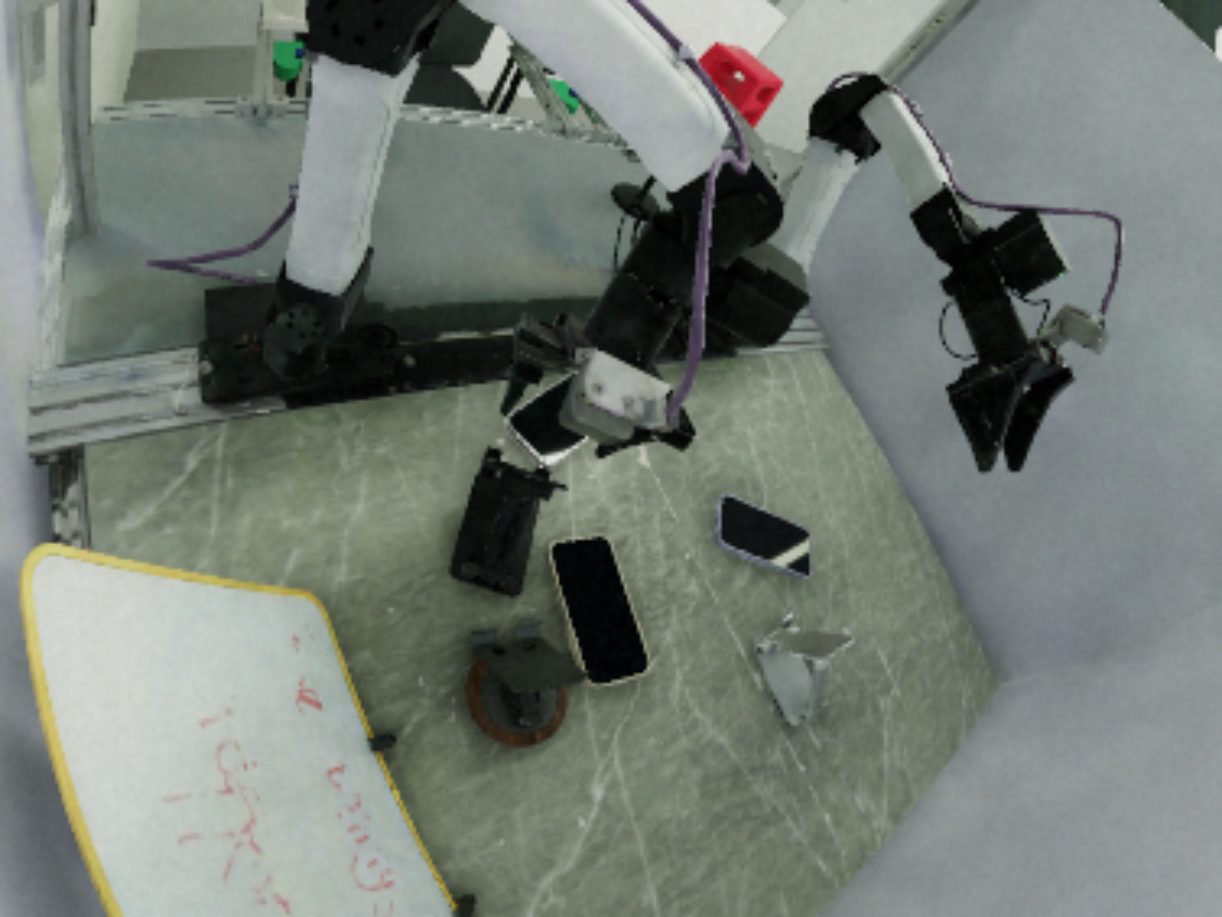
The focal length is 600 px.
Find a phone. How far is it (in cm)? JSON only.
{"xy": [612, 629], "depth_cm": 56.4}
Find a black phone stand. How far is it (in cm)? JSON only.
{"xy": [495, 499], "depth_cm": 57.4}
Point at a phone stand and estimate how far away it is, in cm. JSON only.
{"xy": [505, 713], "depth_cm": 46.9}
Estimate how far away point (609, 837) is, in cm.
46.1
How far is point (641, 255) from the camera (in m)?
0.40
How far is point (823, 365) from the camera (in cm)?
105.4
